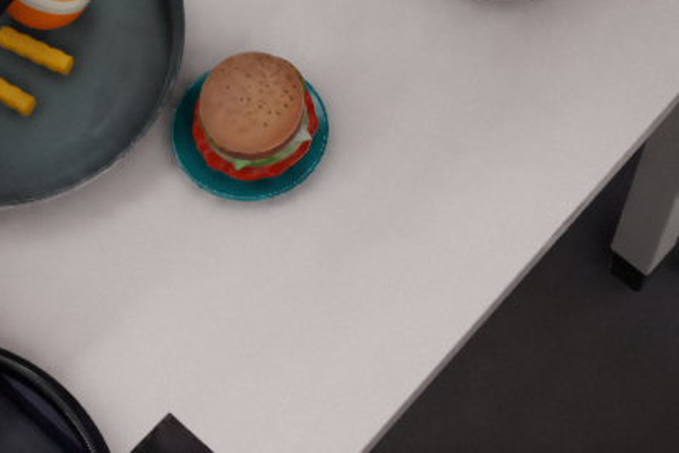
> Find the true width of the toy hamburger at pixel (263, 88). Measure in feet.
0.2
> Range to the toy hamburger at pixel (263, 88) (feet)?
5.1
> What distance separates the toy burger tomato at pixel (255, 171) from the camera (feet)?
5.2
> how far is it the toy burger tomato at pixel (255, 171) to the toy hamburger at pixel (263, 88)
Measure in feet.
0.2
